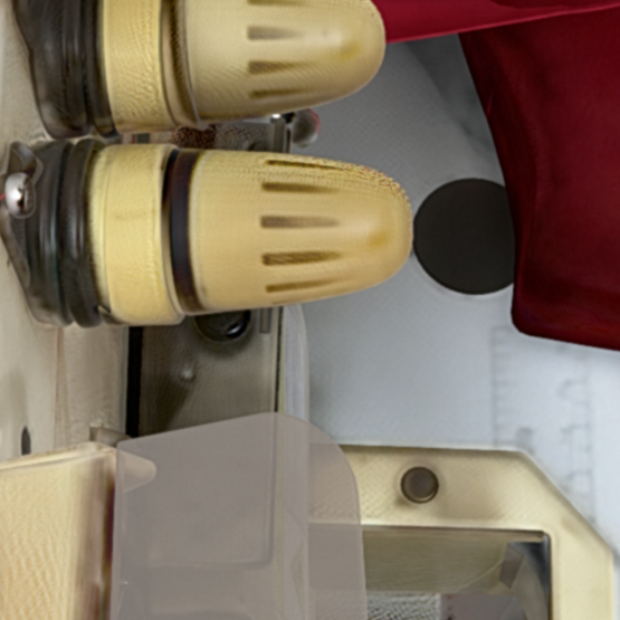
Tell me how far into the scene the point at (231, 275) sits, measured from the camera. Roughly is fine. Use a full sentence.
The distance between the lens and the point at (231, 275) is 0.33 metres.

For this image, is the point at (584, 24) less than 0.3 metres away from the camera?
Nope

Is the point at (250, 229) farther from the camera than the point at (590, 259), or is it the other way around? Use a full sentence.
Of the pair the point at (250, 229) and the point at (590, 259), the one farther out is the point at (590, 259).

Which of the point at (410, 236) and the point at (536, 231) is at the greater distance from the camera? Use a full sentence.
Seen from the camera, of the point at (410, 236) and the point at (536, 231) the further one is the point at (536, 231).

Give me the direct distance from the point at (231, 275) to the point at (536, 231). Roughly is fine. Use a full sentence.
The point at (231, 275) and the point at (536, 231) are 0.17 metres apart.

